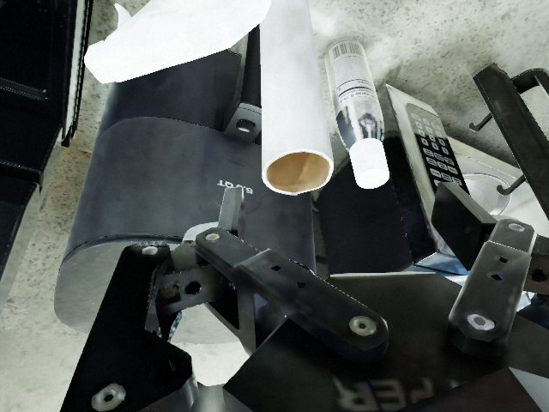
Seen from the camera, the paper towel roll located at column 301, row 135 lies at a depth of nine inches.
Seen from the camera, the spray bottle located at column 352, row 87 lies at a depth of sixteen inches.
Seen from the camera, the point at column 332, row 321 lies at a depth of three inches.
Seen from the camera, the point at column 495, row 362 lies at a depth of three inches.
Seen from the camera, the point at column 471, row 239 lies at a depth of five inches.
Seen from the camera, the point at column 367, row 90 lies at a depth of sixteen inches.
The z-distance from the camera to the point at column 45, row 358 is eighteen inches.
